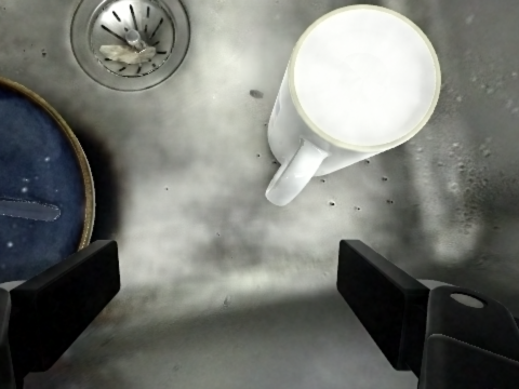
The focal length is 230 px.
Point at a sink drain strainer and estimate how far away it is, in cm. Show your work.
Location: (108, 27)
Edge pixels: (91, 38), (173, 38)
Span in pixels = 173 - 91 = 82 px
Real span ≈ 8.2 cm
Distance = focal length * real span / span in pixels = 230 * 8.2 / 82 = 23.0 cm
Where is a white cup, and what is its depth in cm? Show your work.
Location: (356, 59)
Edge pixels: (302, 33), (368, 157)
Span in pixels = sqrt((368 - 302)^2 + (157 - 33)^2) = 140 px
Real span ≈ 7.5 cm
Distance = focal length * real span / span in pixels = 230 * 7.5 / 140 = 12.3 cm
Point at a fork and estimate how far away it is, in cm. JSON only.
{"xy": [30, 209], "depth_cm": 19.0}
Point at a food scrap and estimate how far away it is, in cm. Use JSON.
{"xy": [150, 51], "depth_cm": 24.6}
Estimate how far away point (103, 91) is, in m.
0.223
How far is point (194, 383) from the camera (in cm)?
11.0
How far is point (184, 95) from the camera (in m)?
0.222
